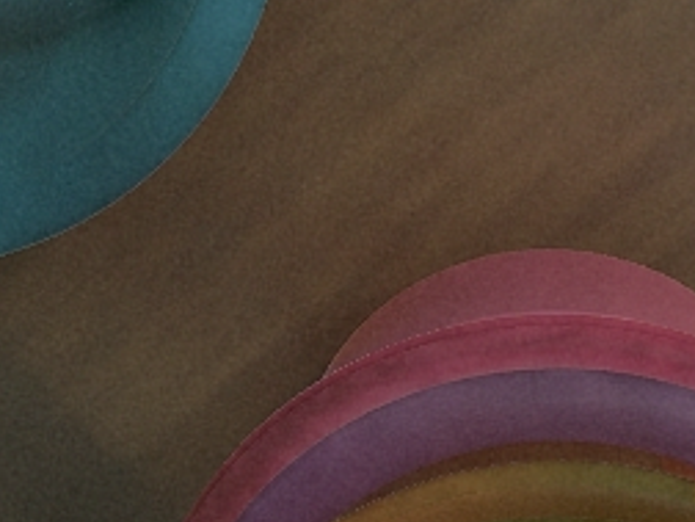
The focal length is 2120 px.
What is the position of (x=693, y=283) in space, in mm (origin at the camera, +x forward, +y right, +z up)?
(237, 39, -2)

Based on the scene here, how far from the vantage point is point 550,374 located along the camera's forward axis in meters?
0.17

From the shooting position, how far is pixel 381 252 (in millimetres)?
238

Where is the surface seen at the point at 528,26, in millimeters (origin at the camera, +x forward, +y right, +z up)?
(228, 19, 25)

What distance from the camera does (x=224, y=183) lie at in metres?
0.24

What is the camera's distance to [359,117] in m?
0.23

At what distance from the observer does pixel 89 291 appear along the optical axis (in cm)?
24.2

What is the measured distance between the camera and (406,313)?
0.667ft

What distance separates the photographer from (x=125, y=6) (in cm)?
22.4

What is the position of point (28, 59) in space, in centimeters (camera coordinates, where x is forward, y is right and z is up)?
(22.4, -3.3, 2.1)

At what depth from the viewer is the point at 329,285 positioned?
0.787ft

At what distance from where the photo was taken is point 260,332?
0.24 metres
